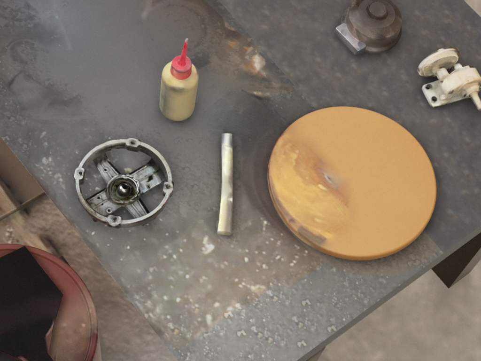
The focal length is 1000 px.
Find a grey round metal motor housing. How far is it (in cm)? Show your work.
Pixel: (96, 208)
Opposite edges: (77, 193), (171, 174)
Span in pixels = sqrt((171 - 77)^2 + (193 - 174)^2) = 96 px
Physical span: about 10.7 cm
Distance = focal length * physical span / span in pixels = 1000 * 10.7 / 96 = 111.5 cm
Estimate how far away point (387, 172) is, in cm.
117.8
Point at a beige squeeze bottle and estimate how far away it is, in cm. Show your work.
Pixel: (176, 98)
Opposite edges: (160, 89), (196, 93)
Span in pixels = sqrt((196 - 160)^2 + (93 - 89)^2) = 36 px
Physical span: about 4.1 cm
Distance = focal length * physical span / span in pixels = 1000 * 4.1 / 36 = 113.9 cm
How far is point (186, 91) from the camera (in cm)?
113.3
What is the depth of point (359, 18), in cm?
125.8
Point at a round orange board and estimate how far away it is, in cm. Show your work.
Pixel: (332, 180)
Opposite edges: (274, 144), (428, 221)
Span in pixels = sqrt((428 - 274)^2 + (221 - 144)^2) = 172 px
Physical span: about 20.1 cm
Distance = focal length * physical span / span in pixels = 1000 * 20.1 / 172 = 116.9 cm
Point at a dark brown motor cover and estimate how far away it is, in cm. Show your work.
Pixel: (360, 36)
Opposite edges: (335, 27), (401, 27)
Span in pixels = 401 - 335 = 66 px
Physical span: about 8.3 cm
Distance = focal length * physical span / span in pixels = 1000 * 8.3 / 66 = 125.8 cm
